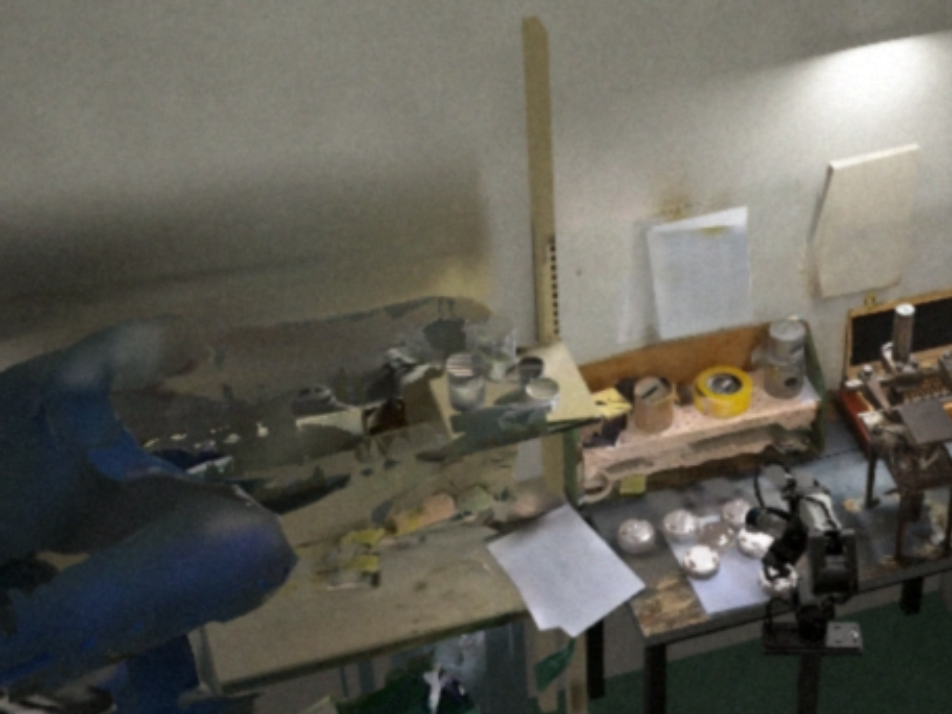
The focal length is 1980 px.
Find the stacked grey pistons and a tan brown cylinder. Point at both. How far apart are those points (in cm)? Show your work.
Stacked grey pistons: at (790, 383), depth: about 453.0 cm
Tan brown cylinder: at (656, 408), depth: about 444.3 cm
Difference across the image: about 31.6 cm
Depth difference = 453.0 - 444.3 = 8.7 cm
Straight-line distance = sqrt(difference across the image^2 + depth difference^2) = sqrt(31.6^2 + 8.7^2) = 32.8 cm
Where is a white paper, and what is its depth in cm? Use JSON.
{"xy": [575, 566], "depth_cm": 441.6}
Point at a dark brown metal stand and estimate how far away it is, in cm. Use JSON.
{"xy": [919, 481], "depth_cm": 426.2}
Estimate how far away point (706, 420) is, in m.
4.522
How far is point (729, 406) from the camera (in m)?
4.495
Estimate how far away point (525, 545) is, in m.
4.482
